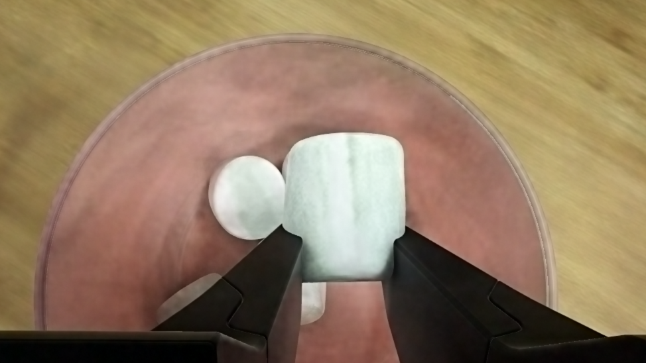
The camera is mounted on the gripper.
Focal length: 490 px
Q1. Estimate the distance between the camera and the marshmallow at (x=349, y=197). No need to be exact. Tell me briefly.
A1. Maybe 10 cm.

Q2. Estimate depth: the surface at (x=273, y=213). No need to be exact. Tell me briefly.
A2. I'd estimate 17 cm.

Q3. What's the z-distance of the surface at (x=296, y=244) from the camera? No need to be exact. Tell me briefly.
A3. The surface at (x=296, y=244) sits about 9 cm away.

Q4. need distance the surface at (x=273, y=213) to the surface at (x=296, y=244)
No need to be exact. Tell me briefly.
A4. roughly 8 cm

Q5. Could you check which is nearer to the camera, the surface at (x=611, y=6) or the surface at (x=359, y=311)? Tell me briefly.
A5. Closer: the surface at (x=359, y=311)

Q6. If you stretched a string from the surface at (x=359, y=311) straight to the marshmallow at (x=349, y=197), how long would it be? No need to be exact. Tell me briefly.
A6. roughly 11 cm

Q7. What is the distance between the surface at (x=594, y=228) and the surface at (x=520, y=26), measured point to point? No need to be exact. Tell me briefly.
A7. The distance is about 10 cm.

